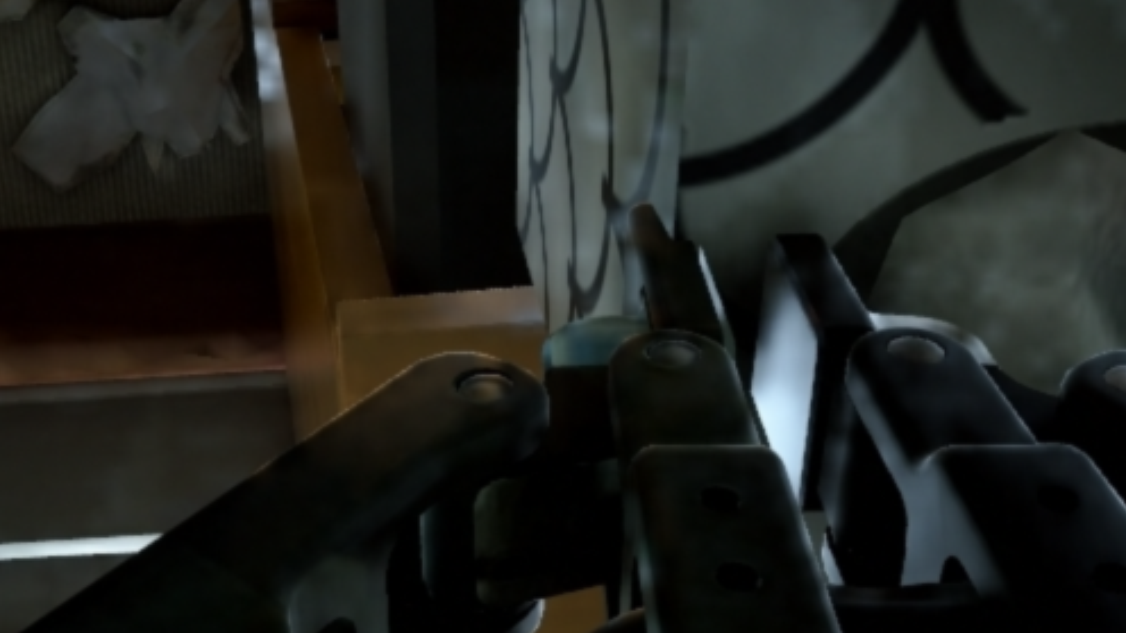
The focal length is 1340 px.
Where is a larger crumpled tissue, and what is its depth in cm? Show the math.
Position in the image: (76, 130)
Edge pixels: (112, 16), (156, 175)
Span in the image = √((156 - 112)² + (175 - 16)²) = 165 px
Actual span ≈ 12.5 cm
Depth = focal length · actual span / span in the image = 1340 · 12.5 / 165 = 101.5 cm
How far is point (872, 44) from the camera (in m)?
0.146
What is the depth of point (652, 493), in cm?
10.0
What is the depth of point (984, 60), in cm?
14.8
